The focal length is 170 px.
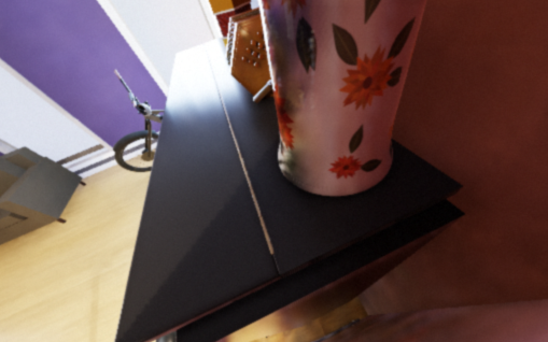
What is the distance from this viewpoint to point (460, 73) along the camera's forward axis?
0.19 metres

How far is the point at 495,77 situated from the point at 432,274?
39.4 centimetres

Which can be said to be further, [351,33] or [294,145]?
[294,145]

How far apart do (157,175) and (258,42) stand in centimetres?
34.5

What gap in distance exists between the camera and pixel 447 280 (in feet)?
1.11

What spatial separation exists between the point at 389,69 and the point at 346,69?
0.04 metres

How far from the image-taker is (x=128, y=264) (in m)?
1.70

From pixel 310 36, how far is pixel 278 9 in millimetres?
30

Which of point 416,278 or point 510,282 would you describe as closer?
point 510,282

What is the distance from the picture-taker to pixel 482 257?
25.4cm

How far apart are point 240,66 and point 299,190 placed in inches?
12.44

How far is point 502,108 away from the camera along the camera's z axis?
173 millimetres

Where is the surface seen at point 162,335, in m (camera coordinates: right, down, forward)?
(-0.117, 0.172, 0.180)

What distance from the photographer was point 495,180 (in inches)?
7.93

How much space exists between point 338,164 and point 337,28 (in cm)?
12.4

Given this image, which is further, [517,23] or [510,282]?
[510,282]

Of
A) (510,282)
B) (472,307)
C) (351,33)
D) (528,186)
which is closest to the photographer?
(351,33)

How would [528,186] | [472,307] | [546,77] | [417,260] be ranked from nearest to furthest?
[546,77]
[528,186]
[472,307]
[417,260]

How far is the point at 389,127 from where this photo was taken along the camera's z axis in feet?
0.61

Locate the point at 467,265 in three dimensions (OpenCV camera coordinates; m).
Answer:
(0.315, 0.153, 0.282)

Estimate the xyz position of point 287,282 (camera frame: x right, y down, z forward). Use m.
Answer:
(0.016, 0.126, 0.196)

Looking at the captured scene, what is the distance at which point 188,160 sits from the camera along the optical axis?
1.155 ft

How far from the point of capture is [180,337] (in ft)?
0.60
